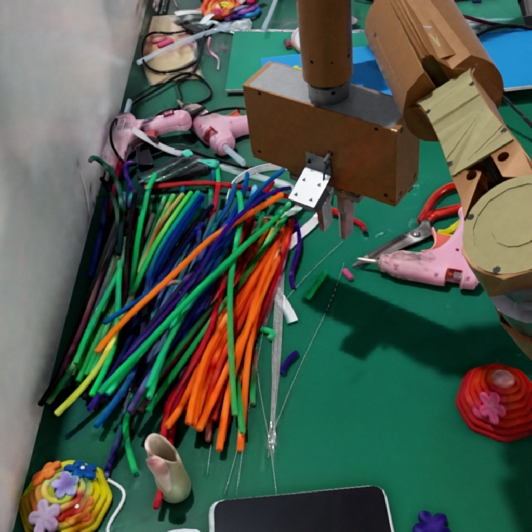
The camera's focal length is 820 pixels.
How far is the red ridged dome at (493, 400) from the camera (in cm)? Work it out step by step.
Actual span ≈ 7.0 cm
Endpoints: (493, 363), (493, 439)
Span in the image = 439 − 363 = 76 px
Distance from the camera = focal length × actual span ÷ span in the image = 820 × 7.0 ÷ 76 = 75.5 cm
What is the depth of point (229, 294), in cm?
85.0
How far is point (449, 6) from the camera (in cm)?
49.5
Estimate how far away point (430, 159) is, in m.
1.048
